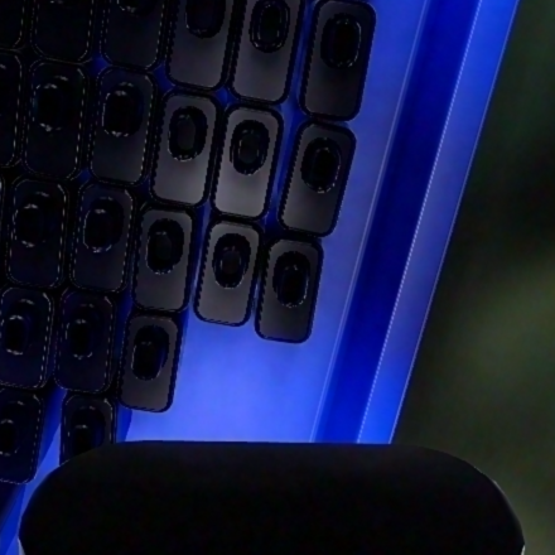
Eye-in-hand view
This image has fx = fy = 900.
Camera-to-point (109, 297) range? Answer in cm. No need to be exact. Number only. 35
Any idea how far point (64, 415) is from point (109, 297)? Answer in cm. No need to be exact. Number only. 5
Distance of point (64, 415) from the lens? Answer in cm. No need to be exact. Number only. 37
Give me the direct distance from point (251, 202) to point (104, 144). Answer in cm. No need to be exact. Number only. 6
